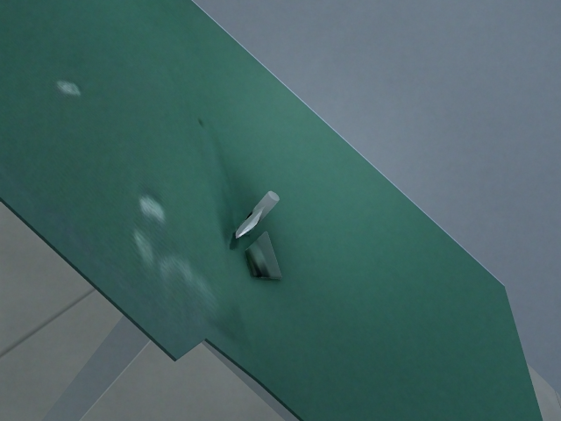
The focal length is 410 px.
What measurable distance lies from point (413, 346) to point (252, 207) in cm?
29.0

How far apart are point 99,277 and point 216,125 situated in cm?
36.7

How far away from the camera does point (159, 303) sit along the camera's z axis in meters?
0.357

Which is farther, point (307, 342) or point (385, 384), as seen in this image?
point (385, 384)

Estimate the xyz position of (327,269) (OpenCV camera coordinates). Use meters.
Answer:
(0.064, 0.081, 0.564)

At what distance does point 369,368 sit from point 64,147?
1.328ft

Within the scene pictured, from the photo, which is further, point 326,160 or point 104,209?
point 326,160

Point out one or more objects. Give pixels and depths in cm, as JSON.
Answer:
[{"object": "dark grey-green flat shard", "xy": [259, 256], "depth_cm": 47.9}]

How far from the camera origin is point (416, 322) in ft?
2.033

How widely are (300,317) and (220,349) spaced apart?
12.2cm

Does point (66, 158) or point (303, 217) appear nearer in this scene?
point (66, 158)

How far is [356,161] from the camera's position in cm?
96.9

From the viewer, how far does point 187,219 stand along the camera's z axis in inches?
17.87

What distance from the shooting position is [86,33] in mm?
594

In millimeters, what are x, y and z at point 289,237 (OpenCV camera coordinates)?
(12, 36, 561)

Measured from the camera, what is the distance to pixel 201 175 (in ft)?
1.735

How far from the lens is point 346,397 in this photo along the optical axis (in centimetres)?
42.0

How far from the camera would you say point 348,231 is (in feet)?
2.248
